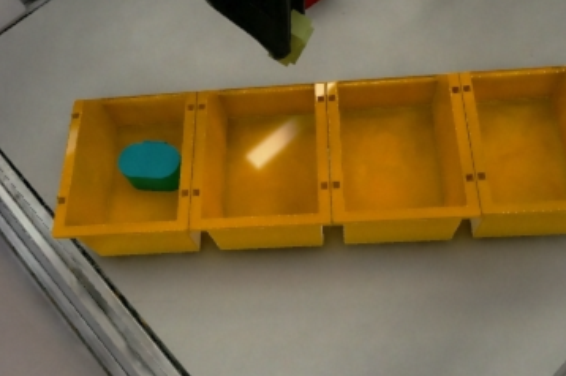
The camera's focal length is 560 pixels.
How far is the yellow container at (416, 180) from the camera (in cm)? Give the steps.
Actual size: about 16.3 cm
Edge pixels: (396, 77), (407, 241)
Size in the image = sqrt((407 - 396)^2 + (241 - 77)^2) = 164 px
Distance from the camera = focal length * actual size / size in the image = 560 * 16.3 / 164 = 55.7 cm
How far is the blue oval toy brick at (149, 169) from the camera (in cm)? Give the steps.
Actual size: about 5.1 cm
Edge pixels: (149, 140), (149, 190)
Size in the image = 190 - 140 = 50 px
Distance from the camera = focal length * actual size / size in the image = 560 * 5.1 / 50 = 57.1 cm
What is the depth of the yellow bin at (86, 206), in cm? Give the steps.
Actual size: about 16.3 cm
Edge pixels: (123, 96), (126, 254)
Size in the image = sqrt((126 - 123)^2 + (254 - 96)^2) = 158 px
Distance from the camera = focal length * actual size / size in the image = 560 * 16.3 / 158 = 57.8 cm
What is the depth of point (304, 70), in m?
0.623
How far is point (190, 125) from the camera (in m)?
0.512
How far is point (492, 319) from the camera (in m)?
0.494
